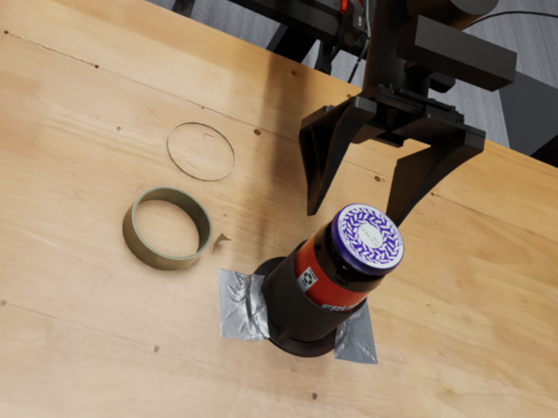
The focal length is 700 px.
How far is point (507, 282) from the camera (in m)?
0.821
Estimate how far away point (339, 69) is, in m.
2.418
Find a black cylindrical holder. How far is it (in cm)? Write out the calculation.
Pixel: (301, 329)
Edge pixels: (261, 264), (335, 334)
Size in pixels = √((335 - 261)² + (334 - 264)²) = 102 px
Real size ≈ 9.8 cm
Depth = focal length · real size / size in pixels = 700 · 9.8 / 102 = 67.3 cm
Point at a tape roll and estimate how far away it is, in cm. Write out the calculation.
Pixel: (128, 226)
Edge pixels: (136, 198), (196, 258)
Size in pixels = √((196 - 136)² + (258 - 198)²) = 85 px
Real size ≈ 8.1 cm
Depth = focal length · real size / size in pixels = 700 · 8.1 / 85 = 66.7 cm
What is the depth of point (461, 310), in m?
0.767
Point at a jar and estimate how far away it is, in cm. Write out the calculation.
Pixel: (347, 288)
Edge pixels: (305, 243), (362, 300)
Size in pixels = √((362 - 305)² + (300 - 243)²) = 81 px
Real size ≈ 6.9 cm
Depth = focal length · real size / size in pixels = 700 · 6.9 / 81 = 59.6 cm
